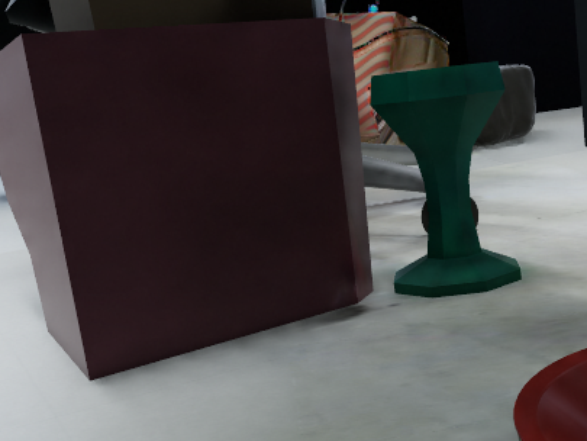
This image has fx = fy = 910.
depth check: the spot at 496,341 beyond the green hourglass-shaped stand located at 463,100? (Y/N)
N
depth check: the spot at 219,311 beyond the spot at 448,428? (Y/N)
Y
depth check: the spot at 422,431 beyond the spot at 128,282? (Y/N)
N
Tell me how far into the scene the spot at 338,299 sits, measured from the camera. Roughly is fine.
87 centimeters
How far are the spot at 219,311 and the spot at 496,341 from each other? Roughly is fine.
25 centimeters
Depth reading at the spot at 165,332? Roughly is fine.
78 centimeters
Determine the distance from the spot at 165,332 to the green hourglass-shaped stand located at 463,100. Roughly is fine.
33 centimeters
